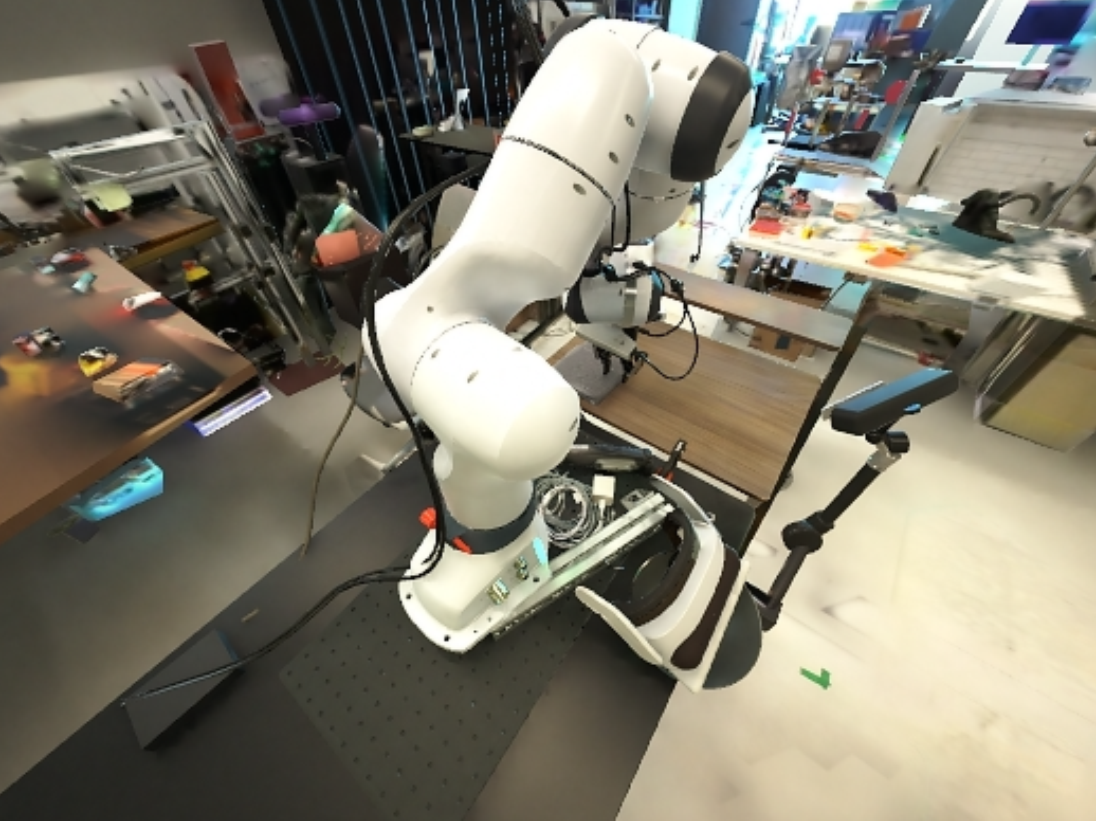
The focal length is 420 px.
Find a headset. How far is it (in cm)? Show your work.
Position in the image: (709, 597)
Endpoints: (632, 648), (714, 524)
Apparent size = sqrt((714 - 632)**2 + (648 - 524)**2) = 149 px
True size ~ 19.7 cm
Distance from the camera = focal length * true size / apparent size = 420 * 19.7 / 149 = 55.5 cm
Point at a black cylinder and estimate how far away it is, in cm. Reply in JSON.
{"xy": [637, 462], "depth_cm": 74.9}
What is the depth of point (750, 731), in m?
1.124
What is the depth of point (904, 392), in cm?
48.8
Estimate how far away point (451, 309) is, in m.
0.365
